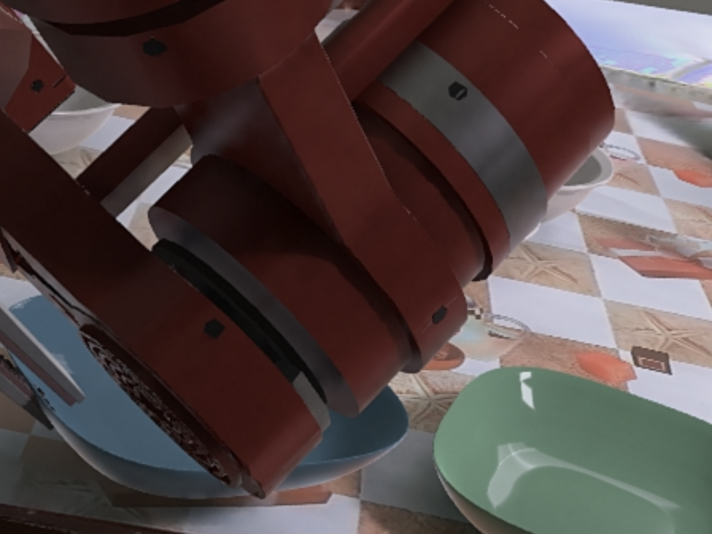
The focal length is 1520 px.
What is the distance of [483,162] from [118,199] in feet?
0.276

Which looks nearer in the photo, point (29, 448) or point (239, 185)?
point (239, 185)

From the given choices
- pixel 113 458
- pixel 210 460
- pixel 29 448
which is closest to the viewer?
pixel 210 460

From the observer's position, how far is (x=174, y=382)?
1.013ft

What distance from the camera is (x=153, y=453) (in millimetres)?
578

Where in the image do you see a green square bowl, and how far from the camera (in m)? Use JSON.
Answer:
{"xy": [671, 487], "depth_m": 0.688}

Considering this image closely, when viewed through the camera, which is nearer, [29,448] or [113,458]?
[113,458]

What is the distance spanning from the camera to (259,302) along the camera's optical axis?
1.080ft

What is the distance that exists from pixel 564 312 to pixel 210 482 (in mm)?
361

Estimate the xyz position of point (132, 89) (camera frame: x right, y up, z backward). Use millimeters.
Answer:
(-40, 31, -266)

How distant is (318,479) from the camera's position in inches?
22.03

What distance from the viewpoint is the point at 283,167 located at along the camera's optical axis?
0.304 meters

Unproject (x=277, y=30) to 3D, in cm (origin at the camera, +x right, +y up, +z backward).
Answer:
(-1.4, 4.1, -26.2)

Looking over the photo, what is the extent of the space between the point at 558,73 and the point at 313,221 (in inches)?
2.60

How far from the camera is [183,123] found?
33.5 centimetres

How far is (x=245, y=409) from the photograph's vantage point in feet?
1.028

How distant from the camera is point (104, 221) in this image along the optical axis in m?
0.323

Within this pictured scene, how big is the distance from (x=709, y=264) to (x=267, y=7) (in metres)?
0.742
